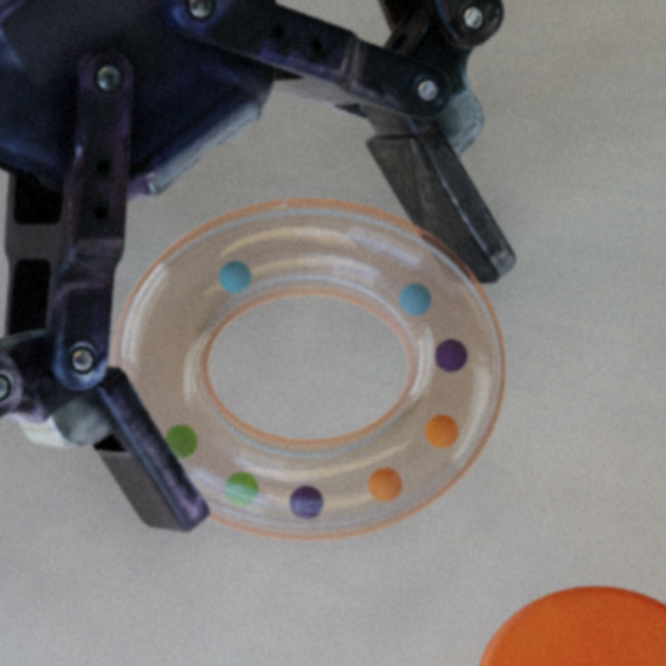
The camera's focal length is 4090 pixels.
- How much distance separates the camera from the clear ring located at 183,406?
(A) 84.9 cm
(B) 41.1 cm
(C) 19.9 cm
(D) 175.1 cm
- (A)
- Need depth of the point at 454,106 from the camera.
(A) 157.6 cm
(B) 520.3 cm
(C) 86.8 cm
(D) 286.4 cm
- (C)
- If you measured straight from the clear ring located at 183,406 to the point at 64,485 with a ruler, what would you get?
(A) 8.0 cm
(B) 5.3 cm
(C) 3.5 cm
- (B)
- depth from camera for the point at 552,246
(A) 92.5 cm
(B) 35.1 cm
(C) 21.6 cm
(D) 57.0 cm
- (A)
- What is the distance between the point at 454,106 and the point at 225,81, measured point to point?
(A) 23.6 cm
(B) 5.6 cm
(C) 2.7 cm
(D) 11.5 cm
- (B)
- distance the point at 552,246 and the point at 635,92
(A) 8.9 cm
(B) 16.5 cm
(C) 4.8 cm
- (C)
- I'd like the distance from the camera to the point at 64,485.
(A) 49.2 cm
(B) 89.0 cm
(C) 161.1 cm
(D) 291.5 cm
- (B)
